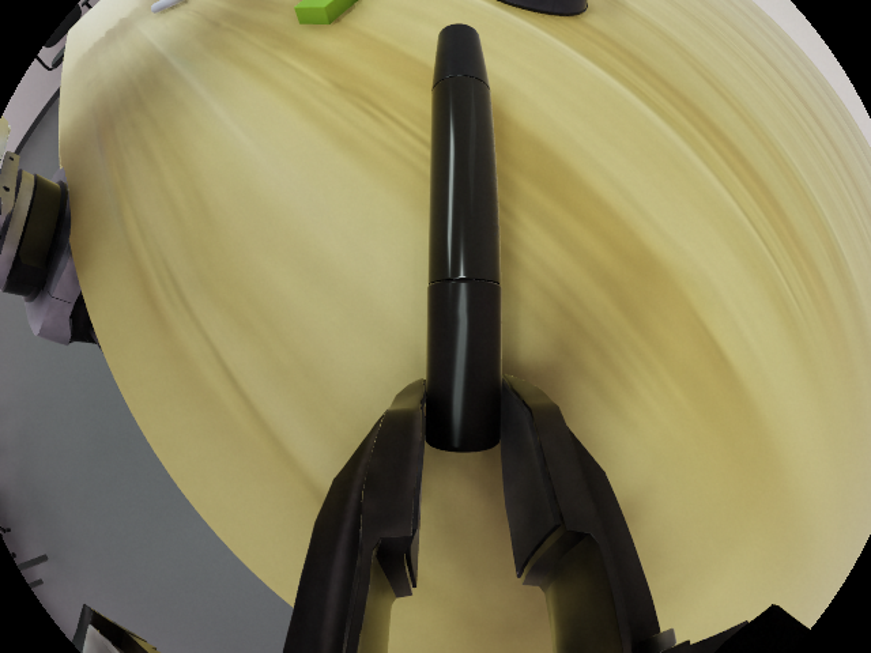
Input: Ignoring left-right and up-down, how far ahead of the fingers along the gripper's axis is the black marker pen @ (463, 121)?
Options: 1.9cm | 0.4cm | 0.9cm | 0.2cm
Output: 1.9cm
